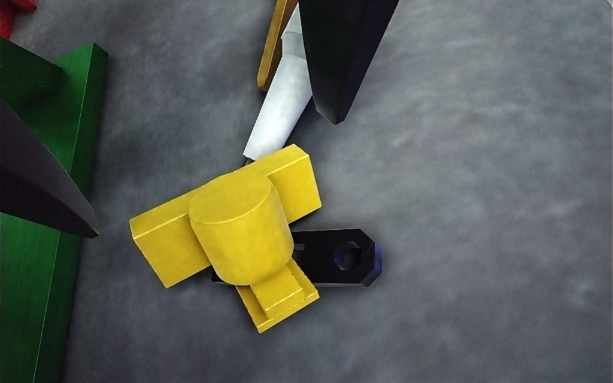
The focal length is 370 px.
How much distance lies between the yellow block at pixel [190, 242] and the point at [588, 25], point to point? 132 mm
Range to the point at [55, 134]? 177 mm
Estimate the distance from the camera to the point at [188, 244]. 103 mm
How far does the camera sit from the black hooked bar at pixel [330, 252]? 108 mm
